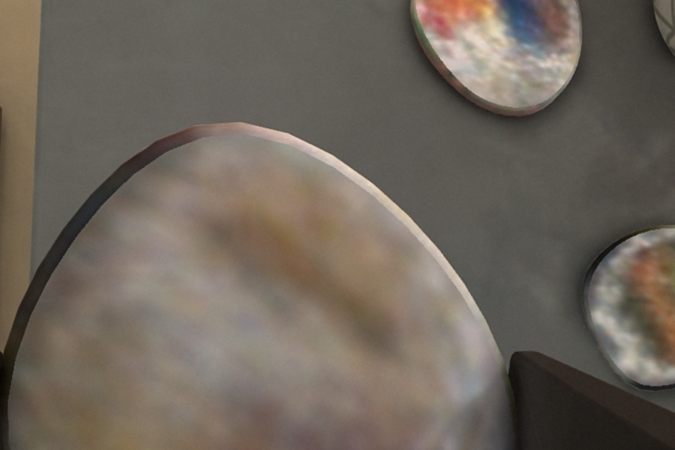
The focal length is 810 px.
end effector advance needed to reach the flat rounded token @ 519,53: 20 centimeters.
